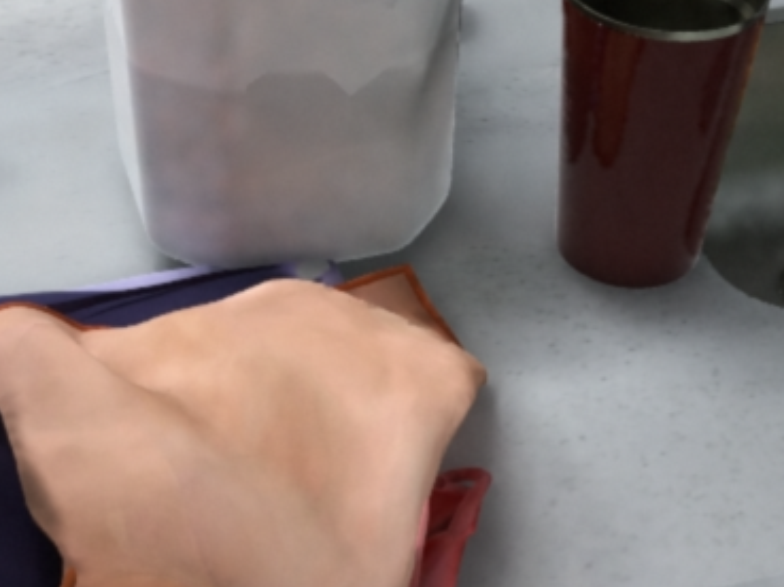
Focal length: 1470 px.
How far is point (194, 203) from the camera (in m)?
0.653
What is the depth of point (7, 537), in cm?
45.9
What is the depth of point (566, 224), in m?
0.684
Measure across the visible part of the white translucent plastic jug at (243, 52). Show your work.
Physical size ≈ 15.5 cm
Endpoints: (108, 52), (458, 52)
Size in pixels = 458 - 108 = 350 px
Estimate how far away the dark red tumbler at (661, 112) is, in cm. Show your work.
Physical size ≈ 7.7 cm
Endpoints: (559, 109), (737, 115)
Size in pixels = √((737 - 559)² + (115 - 109)²) = 178 px
Depth = focal length × physical size / size in pixels = 1470 × 7.7 / 178 = 63.6 cm
